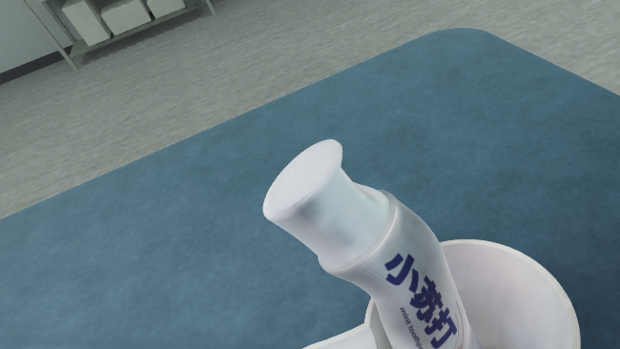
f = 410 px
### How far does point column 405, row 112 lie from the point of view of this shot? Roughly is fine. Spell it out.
Forty-four centimetres

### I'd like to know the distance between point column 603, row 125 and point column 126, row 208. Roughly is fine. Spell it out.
Forty-eight centimetres

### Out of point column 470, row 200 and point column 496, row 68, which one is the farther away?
Point column 496, row 68

